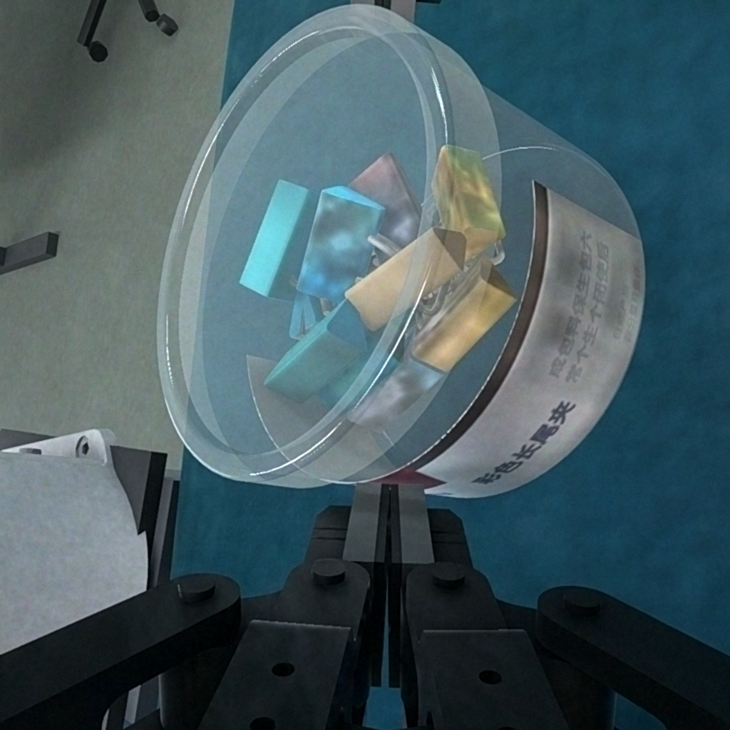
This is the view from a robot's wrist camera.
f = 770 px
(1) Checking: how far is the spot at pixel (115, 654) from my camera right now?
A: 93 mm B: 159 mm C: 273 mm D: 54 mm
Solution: A: 93 mm
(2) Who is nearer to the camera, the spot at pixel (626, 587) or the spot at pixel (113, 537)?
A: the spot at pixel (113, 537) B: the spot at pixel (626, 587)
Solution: B: the spot at pixel (626, 587)
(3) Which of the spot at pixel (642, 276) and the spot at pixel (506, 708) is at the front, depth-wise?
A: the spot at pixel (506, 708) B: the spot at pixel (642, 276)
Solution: A: the spot at pixel (506, 708)
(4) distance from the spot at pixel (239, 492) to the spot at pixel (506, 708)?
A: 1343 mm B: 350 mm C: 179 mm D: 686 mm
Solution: B: 350 mm
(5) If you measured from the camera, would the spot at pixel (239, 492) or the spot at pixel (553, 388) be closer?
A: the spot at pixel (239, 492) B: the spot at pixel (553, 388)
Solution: B: the spot at pixel (553, 388)
